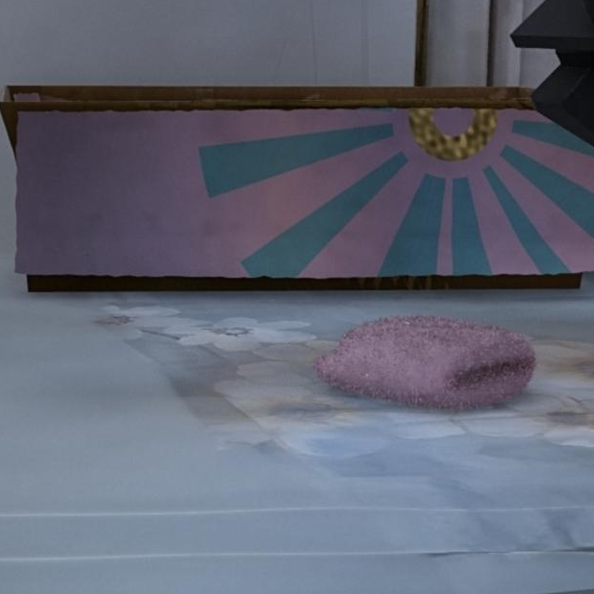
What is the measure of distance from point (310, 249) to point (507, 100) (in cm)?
13.1

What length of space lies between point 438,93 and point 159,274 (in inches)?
10.86

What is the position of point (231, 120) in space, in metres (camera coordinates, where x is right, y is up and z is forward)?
(-0.034, 0.091, 0.851)

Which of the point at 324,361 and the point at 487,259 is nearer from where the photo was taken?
the point at 324,361

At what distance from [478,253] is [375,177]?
6.9 centimetres

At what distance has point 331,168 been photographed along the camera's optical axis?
2.835 feet

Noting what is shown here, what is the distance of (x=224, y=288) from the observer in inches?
34.60

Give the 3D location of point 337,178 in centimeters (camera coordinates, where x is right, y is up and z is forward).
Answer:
(2.1, 6.2, 86.5)

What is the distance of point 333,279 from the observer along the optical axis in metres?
0.891

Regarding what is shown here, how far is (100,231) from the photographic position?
0.846 m

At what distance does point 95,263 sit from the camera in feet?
2.772

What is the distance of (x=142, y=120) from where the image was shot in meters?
0.843

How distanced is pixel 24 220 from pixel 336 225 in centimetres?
16.2

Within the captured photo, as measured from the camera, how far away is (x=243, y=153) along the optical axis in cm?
85.5

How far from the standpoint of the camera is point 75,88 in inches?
39.97
